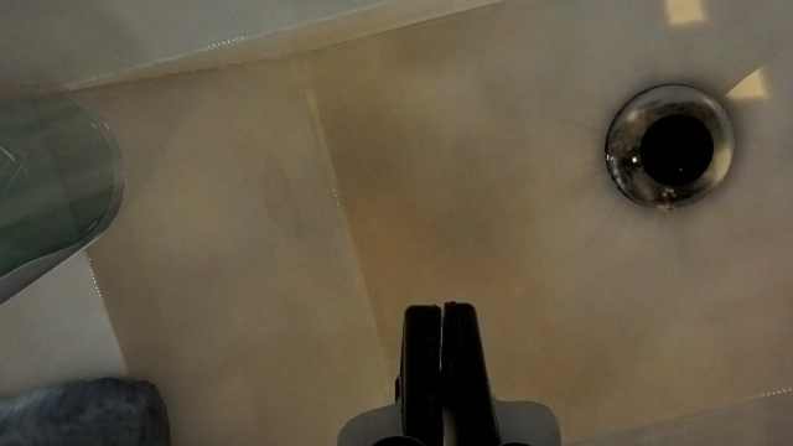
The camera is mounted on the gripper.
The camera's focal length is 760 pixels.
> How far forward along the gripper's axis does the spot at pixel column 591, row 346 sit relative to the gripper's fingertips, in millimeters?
About 224 mm along the axis.
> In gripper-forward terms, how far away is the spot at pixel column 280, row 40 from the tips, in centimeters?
Approx. 18.8 cm.
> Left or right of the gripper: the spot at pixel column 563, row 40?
Pretty sure it's right.
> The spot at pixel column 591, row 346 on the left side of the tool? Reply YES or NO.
NO
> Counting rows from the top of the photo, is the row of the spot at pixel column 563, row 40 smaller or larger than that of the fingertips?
The row number is smaller for the spot at pixel column 563, row 40.
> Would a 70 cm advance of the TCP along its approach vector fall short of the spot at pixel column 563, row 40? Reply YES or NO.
NO
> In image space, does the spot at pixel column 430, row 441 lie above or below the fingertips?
In the image, the spot at pixel column 430, row 441 is below the fingertips.
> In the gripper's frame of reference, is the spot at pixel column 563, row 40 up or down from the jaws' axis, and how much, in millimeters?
Move 25 mm down.
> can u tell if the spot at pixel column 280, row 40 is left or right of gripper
It's left for the spot at pixel column 280, row 40.
